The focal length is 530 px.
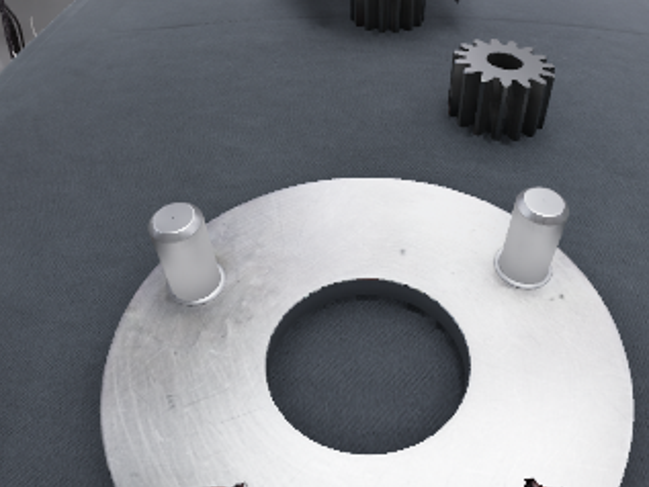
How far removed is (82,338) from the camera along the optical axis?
14.4 centimetres

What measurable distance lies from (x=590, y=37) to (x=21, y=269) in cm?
31.2

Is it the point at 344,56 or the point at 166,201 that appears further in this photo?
the point at 344,56

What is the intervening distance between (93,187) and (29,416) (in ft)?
0.314

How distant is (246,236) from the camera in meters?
0.158

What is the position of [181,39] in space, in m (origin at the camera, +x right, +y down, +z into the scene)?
(-0.083, -0.115, 0.279)

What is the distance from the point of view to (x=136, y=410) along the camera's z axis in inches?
4.71

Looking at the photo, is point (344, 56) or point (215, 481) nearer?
point (215, 481)

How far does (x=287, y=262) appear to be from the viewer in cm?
15.0

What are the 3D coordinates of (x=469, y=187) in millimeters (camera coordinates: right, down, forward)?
(51, -20, 180)

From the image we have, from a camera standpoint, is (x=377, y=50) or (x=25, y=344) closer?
(x=25, y=344)

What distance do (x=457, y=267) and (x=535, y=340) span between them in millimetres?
31

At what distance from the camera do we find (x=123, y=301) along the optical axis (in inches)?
6.02

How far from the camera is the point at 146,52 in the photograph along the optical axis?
271 mm

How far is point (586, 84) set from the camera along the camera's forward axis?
229 mm

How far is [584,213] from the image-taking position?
0.168m

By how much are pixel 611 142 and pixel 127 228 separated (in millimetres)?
194

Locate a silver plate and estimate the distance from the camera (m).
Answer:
(224, 324), 0.136 m
